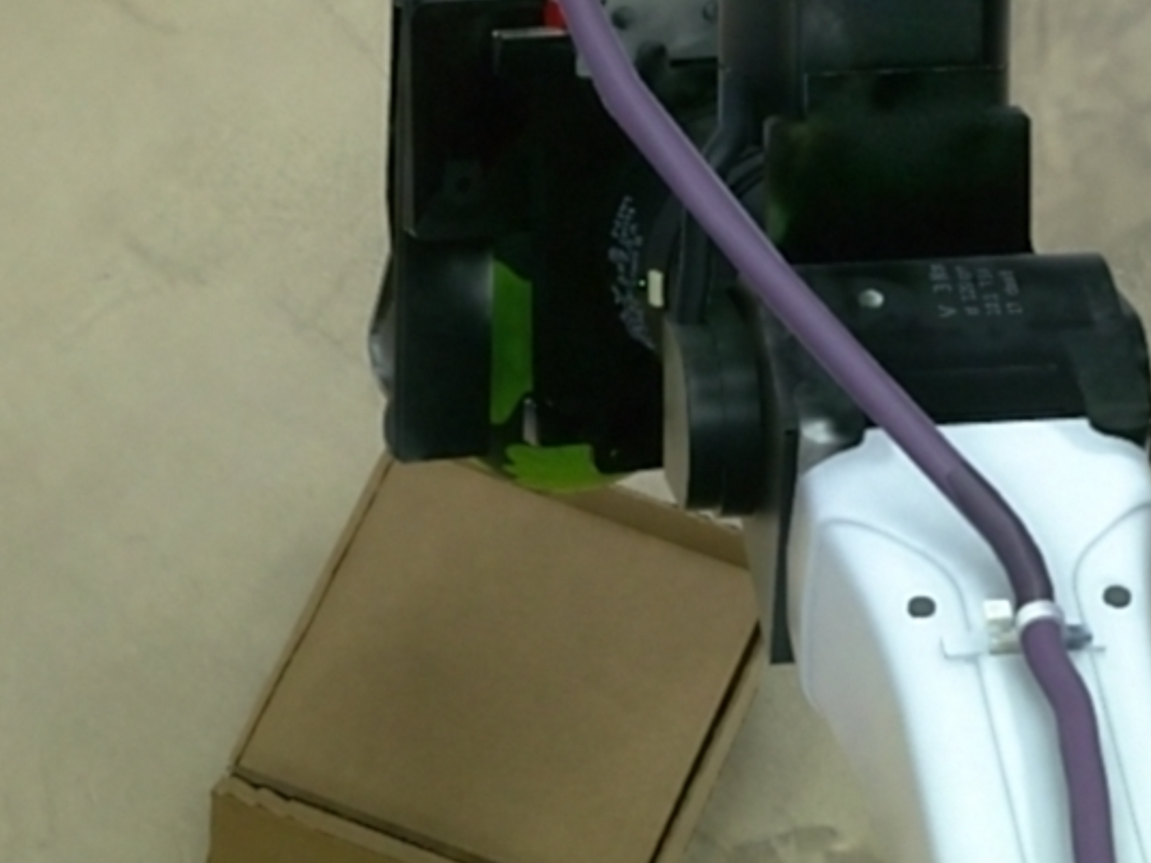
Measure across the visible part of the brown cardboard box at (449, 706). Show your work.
True span ≈ 10.7 cm
Edges: (290, 635), (698, 818)
Span in the image = √((698 − 290)² + (818 − 635)²) = 447 px
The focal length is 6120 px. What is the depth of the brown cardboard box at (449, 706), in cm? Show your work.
Distance = focal length × true span / span in the image = 6120 × 10.7 / 447 = 146.5 cm
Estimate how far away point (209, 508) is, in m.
1.554
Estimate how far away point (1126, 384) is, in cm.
109.1
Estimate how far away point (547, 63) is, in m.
1.252
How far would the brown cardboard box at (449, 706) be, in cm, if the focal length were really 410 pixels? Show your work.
Distance = focal length × true span / span in the image = 410 × 10.7 / 447 = 9.8 cm
